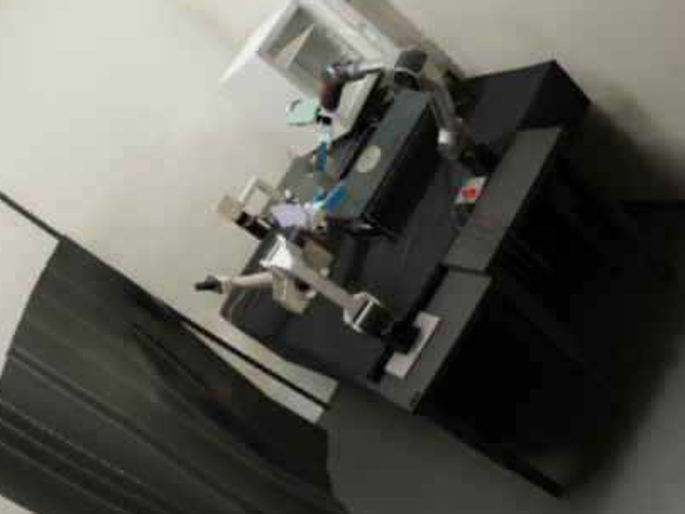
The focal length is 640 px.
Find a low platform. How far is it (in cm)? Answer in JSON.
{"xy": [389, 137], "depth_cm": 204.3}
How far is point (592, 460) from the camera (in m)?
1.682
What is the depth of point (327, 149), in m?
1.925
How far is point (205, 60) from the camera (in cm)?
288.3
